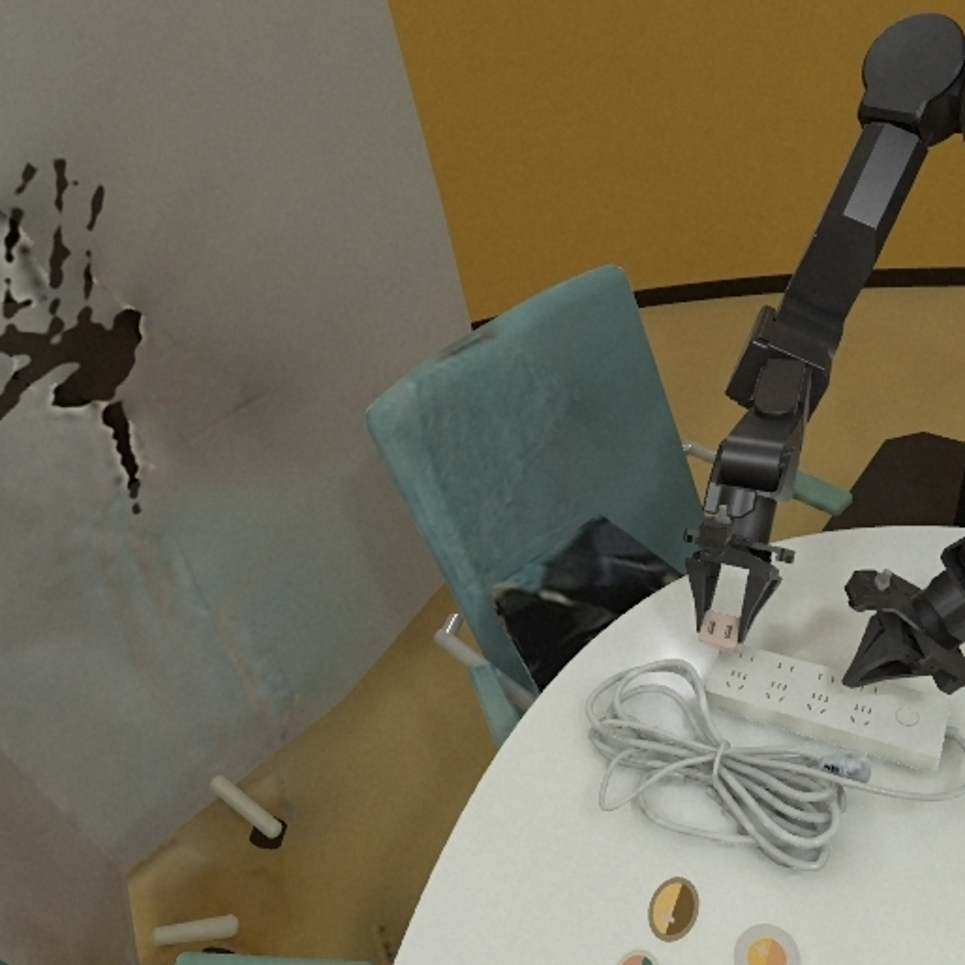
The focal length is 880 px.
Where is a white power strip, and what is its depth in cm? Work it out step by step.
Location: (819, 691)
Edges: (711, 668), (952, 739)
Size in pixels = √((952 − 711)² + (739 − 668)²) = 251 px
True size ≈ 23.4 cm
Depth = focal length × true size / size in pixels = 880 × 23.4 / 251 = 82.0 cm
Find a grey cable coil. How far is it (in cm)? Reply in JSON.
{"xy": [699, 757], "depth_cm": 81.9}
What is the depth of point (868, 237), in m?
1.092
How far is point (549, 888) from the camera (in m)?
0.793
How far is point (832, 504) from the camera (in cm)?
132.1
